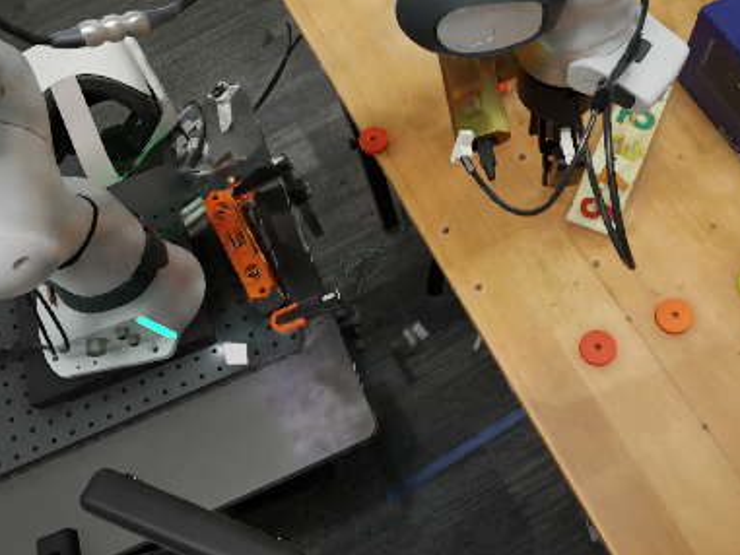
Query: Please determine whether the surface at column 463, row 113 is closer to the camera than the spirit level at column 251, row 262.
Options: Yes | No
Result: Yes
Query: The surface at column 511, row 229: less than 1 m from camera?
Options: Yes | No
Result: Yes
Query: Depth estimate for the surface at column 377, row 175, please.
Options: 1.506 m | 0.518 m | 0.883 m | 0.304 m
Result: 1.506 m
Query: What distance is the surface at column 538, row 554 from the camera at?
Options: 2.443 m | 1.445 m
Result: 1.445 m
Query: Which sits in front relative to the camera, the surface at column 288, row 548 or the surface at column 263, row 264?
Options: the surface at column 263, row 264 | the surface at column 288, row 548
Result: the surface at column 288, row 548
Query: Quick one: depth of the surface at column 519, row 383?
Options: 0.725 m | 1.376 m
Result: 0.725 m
